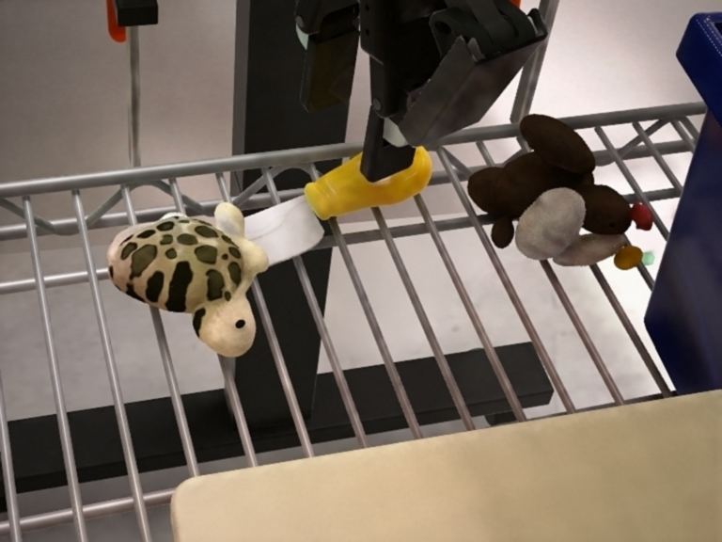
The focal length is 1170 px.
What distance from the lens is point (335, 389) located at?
1213 millimetres

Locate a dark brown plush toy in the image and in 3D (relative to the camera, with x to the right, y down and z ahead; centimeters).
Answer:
[566, 167], at (8.2, -4.1, 46.5)

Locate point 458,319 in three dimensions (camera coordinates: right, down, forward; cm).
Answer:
(11.9, 5.9, 142.8)

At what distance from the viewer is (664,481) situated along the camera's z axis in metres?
0.280

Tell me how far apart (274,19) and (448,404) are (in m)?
0.540

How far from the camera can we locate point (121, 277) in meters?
0.420

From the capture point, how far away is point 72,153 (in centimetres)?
154.6

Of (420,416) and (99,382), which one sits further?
(99,382)

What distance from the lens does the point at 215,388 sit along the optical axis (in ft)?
4.325

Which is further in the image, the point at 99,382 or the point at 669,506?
the point at 99,382

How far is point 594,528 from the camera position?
0.269 meters

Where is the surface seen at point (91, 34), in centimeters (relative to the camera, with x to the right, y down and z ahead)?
(-39.7, -34.8, 171.8)

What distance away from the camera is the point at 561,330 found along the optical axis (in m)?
1.435

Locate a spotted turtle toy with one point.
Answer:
(227, 267)

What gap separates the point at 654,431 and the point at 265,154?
25.3 cm

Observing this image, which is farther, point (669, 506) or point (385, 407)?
point (385, 407)

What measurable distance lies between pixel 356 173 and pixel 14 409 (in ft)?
2.931

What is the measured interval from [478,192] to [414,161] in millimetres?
30

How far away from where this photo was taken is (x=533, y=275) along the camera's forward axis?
149.2 cm
